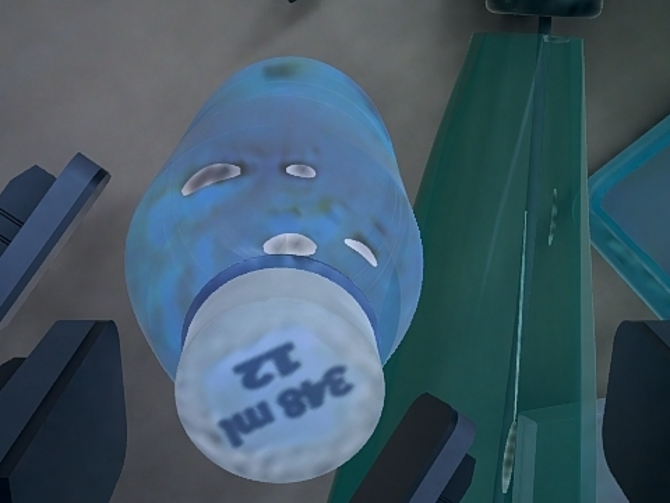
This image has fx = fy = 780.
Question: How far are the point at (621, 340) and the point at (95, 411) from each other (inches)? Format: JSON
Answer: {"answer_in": 2.6}

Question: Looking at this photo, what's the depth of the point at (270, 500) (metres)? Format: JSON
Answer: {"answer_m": 0.270}

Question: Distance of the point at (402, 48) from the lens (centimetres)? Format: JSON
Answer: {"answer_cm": 22.4}

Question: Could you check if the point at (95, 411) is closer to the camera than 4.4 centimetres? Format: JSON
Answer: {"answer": false}

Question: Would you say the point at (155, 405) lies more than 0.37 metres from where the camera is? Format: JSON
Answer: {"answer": false}

